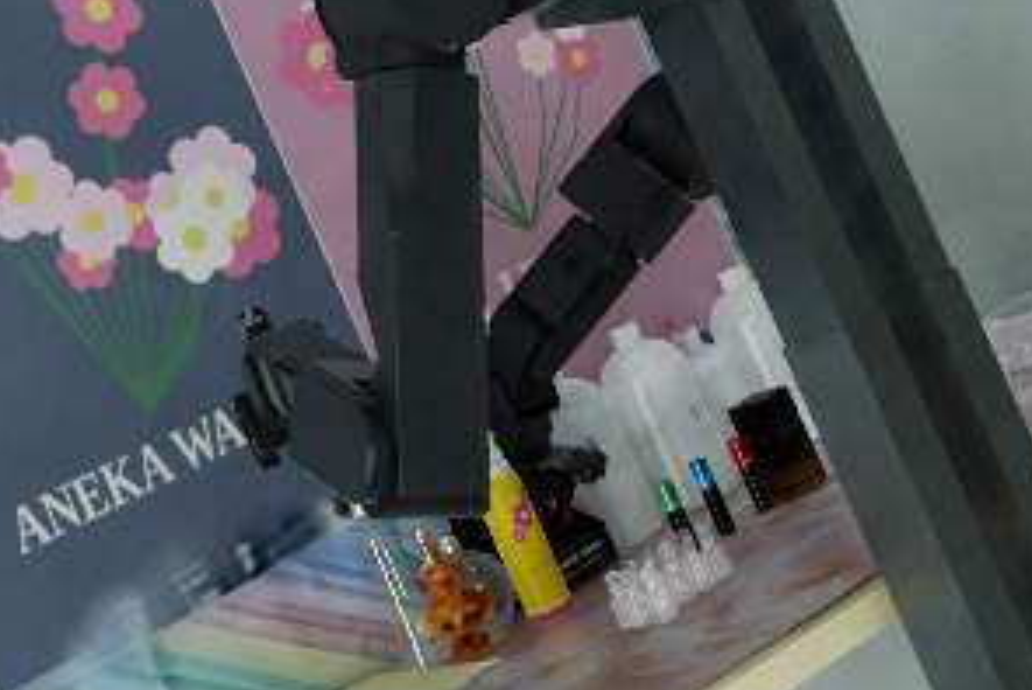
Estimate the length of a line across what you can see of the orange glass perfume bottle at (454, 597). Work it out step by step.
Actual span ≈ 9.9 cm
Edges: (454, 560), (454, 661)
Span in pixels = 661 - 560 = 101 px
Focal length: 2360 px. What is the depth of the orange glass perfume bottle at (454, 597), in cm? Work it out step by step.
Depth = focal length * actual span / span in pixels = 2360 * 9.9 / 101 = 231.3 cm
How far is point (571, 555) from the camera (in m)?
2.385
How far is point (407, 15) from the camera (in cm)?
178.1
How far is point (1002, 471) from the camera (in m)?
1.853
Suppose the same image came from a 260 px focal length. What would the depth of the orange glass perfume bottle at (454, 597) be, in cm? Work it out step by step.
Depth = focal length * actual span / span in pixels = 260 * 9.9 / 101 = 25.5 cm
